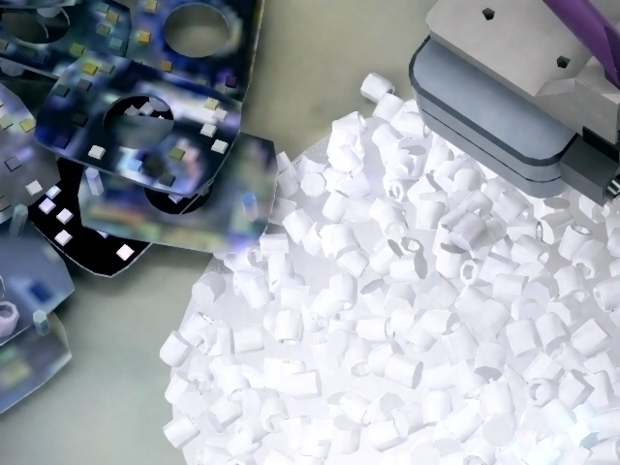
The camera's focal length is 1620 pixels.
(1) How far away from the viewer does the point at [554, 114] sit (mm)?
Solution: about 345 mm
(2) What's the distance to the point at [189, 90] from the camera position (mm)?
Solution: about 511 mm
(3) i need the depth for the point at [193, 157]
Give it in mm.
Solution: about 497 mm
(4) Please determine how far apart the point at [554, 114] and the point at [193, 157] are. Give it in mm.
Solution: about 176 mm
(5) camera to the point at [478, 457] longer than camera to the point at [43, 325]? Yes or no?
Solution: no
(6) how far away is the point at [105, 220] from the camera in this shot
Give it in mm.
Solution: about 503 mm
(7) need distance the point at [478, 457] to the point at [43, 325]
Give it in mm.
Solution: about 144 mm
